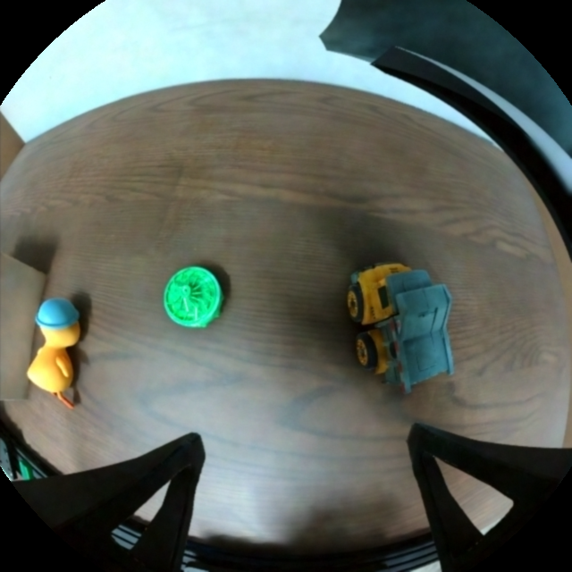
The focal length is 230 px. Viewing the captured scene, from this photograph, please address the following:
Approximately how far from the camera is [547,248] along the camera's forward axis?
0.856 ft

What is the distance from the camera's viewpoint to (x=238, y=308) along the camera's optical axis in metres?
0.204

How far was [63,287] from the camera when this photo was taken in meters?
0.200

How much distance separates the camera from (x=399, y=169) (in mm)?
270

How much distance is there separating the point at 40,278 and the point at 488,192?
71.6 cm

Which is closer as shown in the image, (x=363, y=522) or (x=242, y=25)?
(x=363, y=522)

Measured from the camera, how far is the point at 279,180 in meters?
0.250

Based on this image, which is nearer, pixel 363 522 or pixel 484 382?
pixel 363 522

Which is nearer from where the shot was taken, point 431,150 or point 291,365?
point 291,365

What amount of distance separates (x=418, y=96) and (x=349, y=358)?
531mm

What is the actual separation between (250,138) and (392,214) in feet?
0.701

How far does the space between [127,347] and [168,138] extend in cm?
29.9

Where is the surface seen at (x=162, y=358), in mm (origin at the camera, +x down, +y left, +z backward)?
(67, 114, -186)

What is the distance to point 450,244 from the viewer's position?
0.237m

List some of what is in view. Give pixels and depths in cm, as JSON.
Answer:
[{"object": "yellow duck toy", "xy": [52, 379], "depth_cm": 13.5}, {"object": "green round toy", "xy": [194, 290], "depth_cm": 17.7}]

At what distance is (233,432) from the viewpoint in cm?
17.1

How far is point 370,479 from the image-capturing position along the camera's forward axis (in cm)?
15.8

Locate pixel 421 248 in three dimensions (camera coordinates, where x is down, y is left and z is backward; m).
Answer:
(-0.042, -0.154, -0.232)
